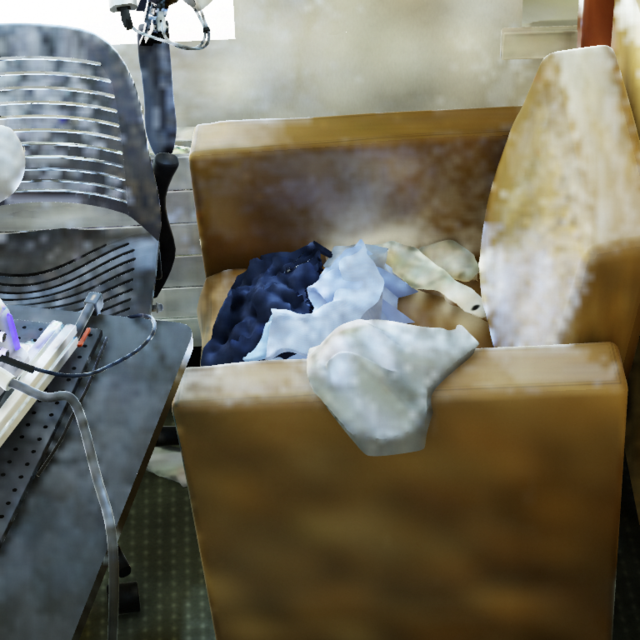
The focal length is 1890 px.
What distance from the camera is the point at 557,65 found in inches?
124.40

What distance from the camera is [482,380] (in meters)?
2.778

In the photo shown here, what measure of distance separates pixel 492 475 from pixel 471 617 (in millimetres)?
317

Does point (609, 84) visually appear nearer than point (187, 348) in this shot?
No

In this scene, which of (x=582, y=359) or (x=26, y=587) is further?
(x=582, y=359)

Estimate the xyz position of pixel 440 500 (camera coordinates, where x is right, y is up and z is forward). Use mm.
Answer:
(184, -276, 2888)

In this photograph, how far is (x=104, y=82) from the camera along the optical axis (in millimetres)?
3232

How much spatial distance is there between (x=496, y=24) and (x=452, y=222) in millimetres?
370

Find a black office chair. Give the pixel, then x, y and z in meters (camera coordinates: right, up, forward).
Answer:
[119,267], at (-0.356, 0.093, 3.362)

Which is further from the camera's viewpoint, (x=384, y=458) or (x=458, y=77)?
(x=458, y=77)

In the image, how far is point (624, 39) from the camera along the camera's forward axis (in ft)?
10.439

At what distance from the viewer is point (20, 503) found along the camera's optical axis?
249.8 centimetres

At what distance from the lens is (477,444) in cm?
281.8

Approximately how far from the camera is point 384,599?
119.13 inches

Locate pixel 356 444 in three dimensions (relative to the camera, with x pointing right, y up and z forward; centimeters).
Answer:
(5.2, -17.9, 272.3)

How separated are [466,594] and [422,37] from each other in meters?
1.037

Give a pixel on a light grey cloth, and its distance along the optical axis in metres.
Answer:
(359, 379), 2.734 metres

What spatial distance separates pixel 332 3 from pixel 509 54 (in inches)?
13.14

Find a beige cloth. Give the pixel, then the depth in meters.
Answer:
(439, 274), 3.332 meters

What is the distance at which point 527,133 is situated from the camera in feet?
10.386
